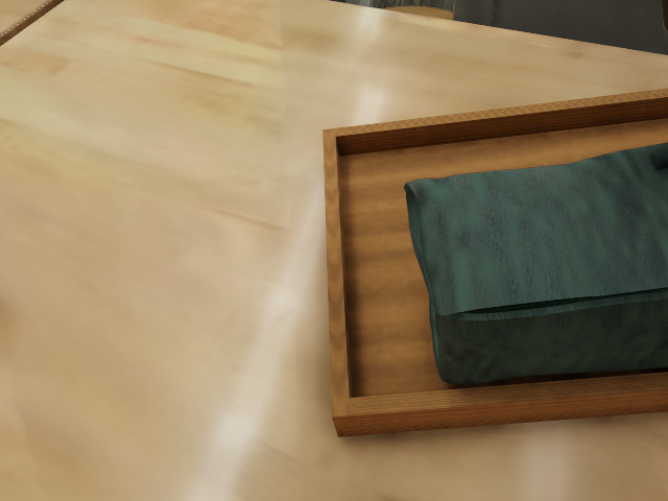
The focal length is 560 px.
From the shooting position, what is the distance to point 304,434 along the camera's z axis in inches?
10.46

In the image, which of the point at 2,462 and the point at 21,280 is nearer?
the point at 2,462

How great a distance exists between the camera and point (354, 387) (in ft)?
0.88

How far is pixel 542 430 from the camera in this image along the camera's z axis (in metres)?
0.25

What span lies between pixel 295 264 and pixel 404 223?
6.7 cm

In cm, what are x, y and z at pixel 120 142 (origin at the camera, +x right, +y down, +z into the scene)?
(-15.9, -8.0, 41.9)

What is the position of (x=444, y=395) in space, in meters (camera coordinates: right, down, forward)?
(0.048, 0.063, 0.243)

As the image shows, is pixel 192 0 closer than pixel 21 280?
No

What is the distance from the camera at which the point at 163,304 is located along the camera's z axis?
32.3 cm

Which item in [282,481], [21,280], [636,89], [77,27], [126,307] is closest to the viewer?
[282,481]

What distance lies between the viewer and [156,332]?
12.26 inches

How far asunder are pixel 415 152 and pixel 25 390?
0.26 metres

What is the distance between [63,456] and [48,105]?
0.999 ft

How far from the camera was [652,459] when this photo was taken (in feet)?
0.79

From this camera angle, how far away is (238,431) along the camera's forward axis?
0.27 metres

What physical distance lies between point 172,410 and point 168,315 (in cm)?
5.8

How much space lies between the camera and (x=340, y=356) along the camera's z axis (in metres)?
0.26
